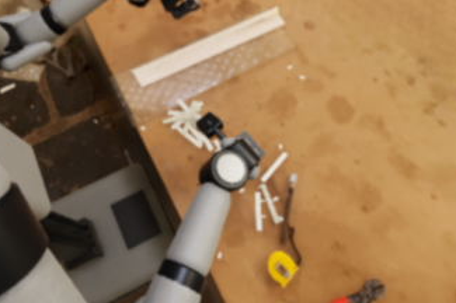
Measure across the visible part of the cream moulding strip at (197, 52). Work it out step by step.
Physical size ≈ 45.6 cm
Opposite edges: (136, 79), (280, 16)
Size in the image = √((280 − 136)² + (79 − 16)²) = 157 px
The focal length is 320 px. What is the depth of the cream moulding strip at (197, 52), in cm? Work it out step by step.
Depth = focal length × physical size ÷ size in the image = 320 × 45.6 ÷ 157 = 92.9 cm
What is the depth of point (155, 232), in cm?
129.7
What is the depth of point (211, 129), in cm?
63.9
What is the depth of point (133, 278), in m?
1.242
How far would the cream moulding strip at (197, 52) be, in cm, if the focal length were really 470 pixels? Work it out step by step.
Depth = focal length × physical size ÷ size in the image = 470 × 45.6 ÷ 157 = 136.5 cm
